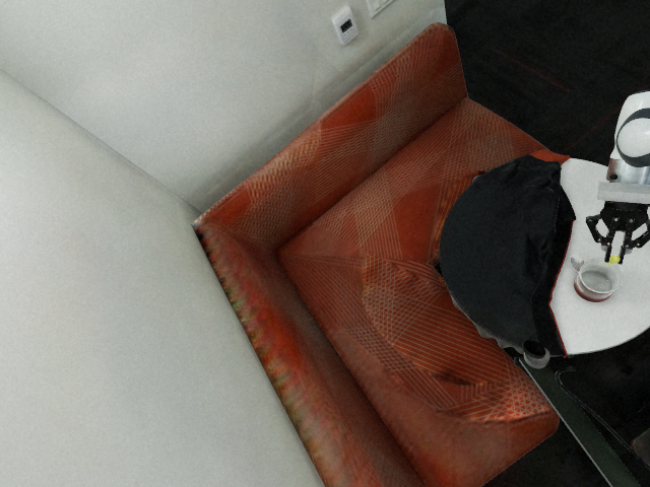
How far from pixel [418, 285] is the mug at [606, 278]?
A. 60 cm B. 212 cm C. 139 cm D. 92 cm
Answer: A
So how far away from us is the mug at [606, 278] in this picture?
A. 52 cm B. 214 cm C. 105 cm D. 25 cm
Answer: C
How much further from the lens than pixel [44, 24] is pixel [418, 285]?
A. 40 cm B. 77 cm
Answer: A
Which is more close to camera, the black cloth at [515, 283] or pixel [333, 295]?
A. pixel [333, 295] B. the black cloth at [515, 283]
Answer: B
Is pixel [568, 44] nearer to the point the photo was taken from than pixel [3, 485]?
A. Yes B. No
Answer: B
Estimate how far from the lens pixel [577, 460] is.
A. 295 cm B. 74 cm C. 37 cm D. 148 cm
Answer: D
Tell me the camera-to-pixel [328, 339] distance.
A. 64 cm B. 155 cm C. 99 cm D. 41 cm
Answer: B
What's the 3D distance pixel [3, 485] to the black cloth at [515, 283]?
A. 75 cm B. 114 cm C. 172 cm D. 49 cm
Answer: B
